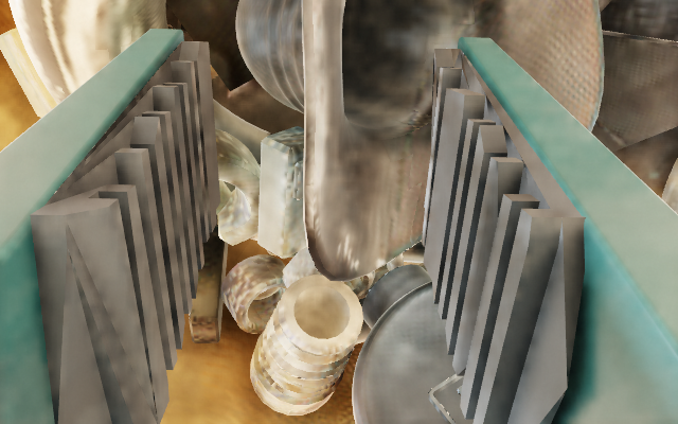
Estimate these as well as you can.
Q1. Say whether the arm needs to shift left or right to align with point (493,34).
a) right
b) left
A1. a

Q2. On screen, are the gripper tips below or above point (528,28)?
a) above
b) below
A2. b

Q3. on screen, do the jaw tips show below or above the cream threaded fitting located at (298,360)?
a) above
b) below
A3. a

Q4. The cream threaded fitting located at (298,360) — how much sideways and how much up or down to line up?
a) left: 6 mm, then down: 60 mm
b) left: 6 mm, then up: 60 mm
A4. a

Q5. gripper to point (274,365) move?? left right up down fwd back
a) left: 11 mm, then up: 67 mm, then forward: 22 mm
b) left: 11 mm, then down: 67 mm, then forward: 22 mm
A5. b

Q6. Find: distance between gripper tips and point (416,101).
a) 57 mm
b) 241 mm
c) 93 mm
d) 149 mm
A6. a

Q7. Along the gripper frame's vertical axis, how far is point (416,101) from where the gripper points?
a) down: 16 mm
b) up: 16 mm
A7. a

